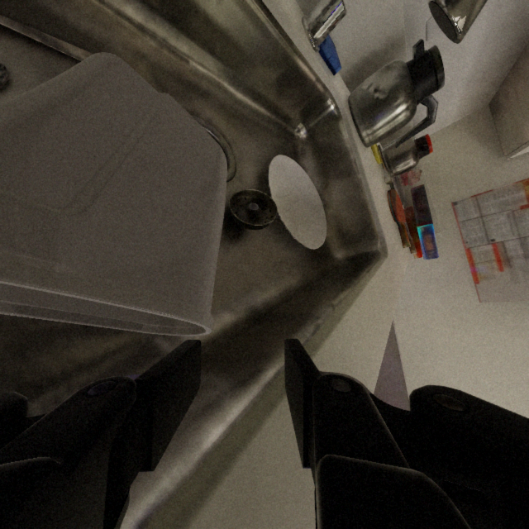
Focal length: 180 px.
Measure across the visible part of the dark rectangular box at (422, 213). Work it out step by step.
True span ≈ 44.1 cm
Endpoints: (417, 186), (431, 258)
Span in pixels = √((431 - 417)² + (258 - 186)²) = 73 px
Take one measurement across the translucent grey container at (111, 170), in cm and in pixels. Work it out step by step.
True span ≈ 22.4 cm
Endpoints: (104, 327), (117, 56)
Span in pixels = √((117 - 104)² + (327 - 56)²) = 271 px
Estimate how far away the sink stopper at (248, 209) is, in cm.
29.6
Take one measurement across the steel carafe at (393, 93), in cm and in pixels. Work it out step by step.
True span ≈ 20.7 cm
Endpoints: (377, 71), (421, 130)
Span in pixels = √((421 - 377)² + (130 - 71)²) = 74 px
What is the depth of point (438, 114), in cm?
94.4
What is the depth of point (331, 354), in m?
0.154
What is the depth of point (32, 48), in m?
0.166
